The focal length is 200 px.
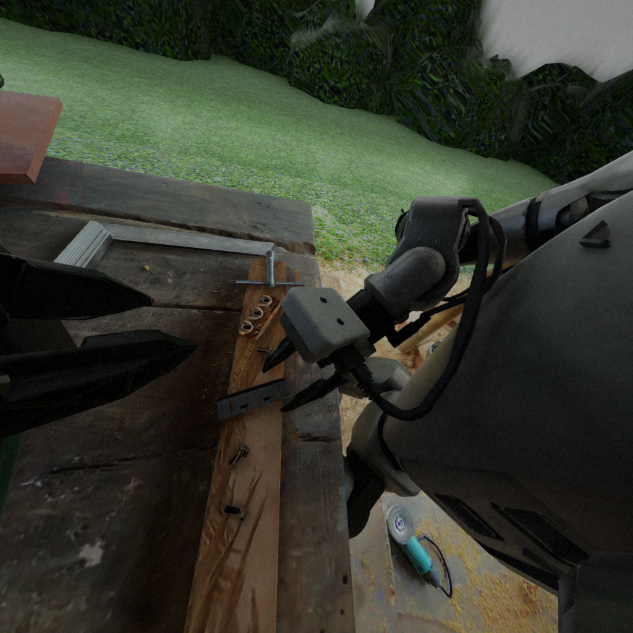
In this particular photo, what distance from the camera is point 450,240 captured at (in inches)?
6.34

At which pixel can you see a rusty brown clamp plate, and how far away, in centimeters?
[257,324], 27.7 centimeters

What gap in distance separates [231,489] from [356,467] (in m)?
0.228

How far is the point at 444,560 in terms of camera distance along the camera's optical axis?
2.526 feet

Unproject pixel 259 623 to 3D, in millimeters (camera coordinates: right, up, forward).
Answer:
(-42, -225, 148)

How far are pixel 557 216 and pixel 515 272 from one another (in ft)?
0.384

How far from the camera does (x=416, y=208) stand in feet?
0.558

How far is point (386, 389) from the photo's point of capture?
424 mm

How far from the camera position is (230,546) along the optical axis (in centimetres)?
16.5

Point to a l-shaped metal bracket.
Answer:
(78,254)

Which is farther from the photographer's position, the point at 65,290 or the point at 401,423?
the point at 401,423

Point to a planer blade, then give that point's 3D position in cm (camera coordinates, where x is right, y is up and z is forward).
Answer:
(241, 400), at (-8.3, -9.3, 22.1)

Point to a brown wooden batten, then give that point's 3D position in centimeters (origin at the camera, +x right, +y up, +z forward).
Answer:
[232, 558], at (-6.8, -19.5, 16.2)

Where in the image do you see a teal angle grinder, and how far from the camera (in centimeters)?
[412,549], 73.8 centimeters

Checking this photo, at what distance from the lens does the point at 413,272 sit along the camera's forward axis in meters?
0.159

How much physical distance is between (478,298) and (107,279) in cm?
19.5

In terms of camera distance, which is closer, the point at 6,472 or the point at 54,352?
the point at 54,352

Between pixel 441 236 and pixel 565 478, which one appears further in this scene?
pixel 441 236

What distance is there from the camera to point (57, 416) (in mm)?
65

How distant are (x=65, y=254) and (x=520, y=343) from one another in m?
0.514

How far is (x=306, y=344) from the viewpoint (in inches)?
4.81

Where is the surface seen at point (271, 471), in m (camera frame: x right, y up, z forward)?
(-0.044, -0.152, 0.197)
